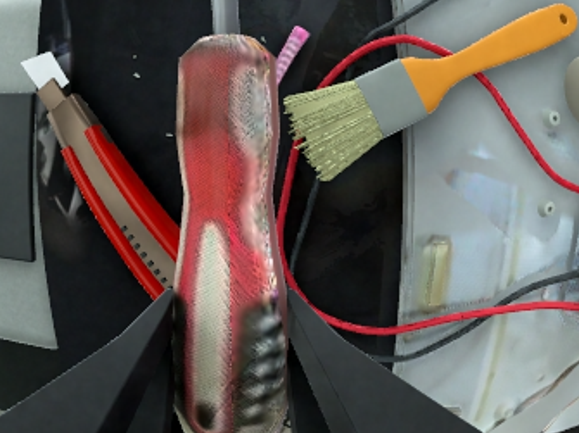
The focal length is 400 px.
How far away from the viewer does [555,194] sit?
189 mm

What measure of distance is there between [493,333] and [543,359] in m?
0.050

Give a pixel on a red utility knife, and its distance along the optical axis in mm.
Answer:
(76, 135), 173 mm

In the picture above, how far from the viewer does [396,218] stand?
0.222 metres

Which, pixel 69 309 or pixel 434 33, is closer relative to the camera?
pixel 434 33

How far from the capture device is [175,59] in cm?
19.0

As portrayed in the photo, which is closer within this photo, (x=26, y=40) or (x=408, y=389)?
(x=408, y=389)

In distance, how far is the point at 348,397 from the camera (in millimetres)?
60

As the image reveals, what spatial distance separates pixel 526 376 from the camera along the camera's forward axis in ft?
0.690

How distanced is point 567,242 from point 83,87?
288mm

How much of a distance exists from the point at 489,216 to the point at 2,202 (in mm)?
470

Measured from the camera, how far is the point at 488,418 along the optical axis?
217 millimetres

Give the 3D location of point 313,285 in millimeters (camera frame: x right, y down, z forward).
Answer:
(14, 39, 224)

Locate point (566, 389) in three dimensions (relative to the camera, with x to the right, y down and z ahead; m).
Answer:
(0.197, 0.118, 0.212)

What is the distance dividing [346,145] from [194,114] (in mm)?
97

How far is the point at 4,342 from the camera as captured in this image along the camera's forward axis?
2.004 feet

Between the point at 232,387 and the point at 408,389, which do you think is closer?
the point at 408,389

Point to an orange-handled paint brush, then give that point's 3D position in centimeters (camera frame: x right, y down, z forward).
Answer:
(327, 128), at (1.7, -3.9, 17.3)

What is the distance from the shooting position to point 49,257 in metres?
0.202
